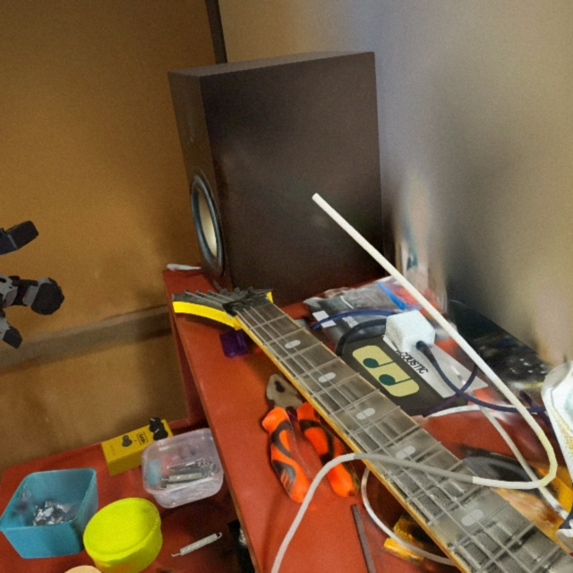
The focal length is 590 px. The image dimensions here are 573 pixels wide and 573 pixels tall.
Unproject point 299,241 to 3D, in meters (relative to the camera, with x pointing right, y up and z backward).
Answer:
(0.016, 0.056, -0.729)

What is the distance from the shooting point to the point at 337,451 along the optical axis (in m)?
0.464

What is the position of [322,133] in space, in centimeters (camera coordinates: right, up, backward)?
(4.3, 18.0, -69.4)

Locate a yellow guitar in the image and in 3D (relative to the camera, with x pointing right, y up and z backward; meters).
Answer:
(380, 428), at (0.065, -0.098, -0.404)

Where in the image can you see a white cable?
[431, 310]

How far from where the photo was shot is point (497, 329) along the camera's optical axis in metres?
0.580

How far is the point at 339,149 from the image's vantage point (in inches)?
27.94

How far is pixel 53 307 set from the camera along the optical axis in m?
0.955

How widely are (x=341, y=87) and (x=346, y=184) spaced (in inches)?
4.55

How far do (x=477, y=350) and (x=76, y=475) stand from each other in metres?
0.604

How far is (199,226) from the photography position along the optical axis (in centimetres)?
80.5

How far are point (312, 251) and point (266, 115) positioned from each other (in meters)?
0.178

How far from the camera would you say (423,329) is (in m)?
0.577

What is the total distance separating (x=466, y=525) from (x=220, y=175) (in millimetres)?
459

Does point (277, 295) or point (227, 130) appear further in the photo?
point (277, 295)

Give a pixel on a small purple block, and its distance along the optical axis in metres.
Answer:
(235, 341), 0.667 metres

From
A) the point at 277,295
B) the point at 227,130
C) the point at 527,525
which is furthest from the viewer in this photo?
the point at 277,295

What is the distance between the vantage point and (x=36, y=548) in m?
0.763

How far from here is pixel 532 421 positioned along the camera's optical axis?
12.59 inches

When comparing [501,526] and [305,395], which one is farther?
[305,395]
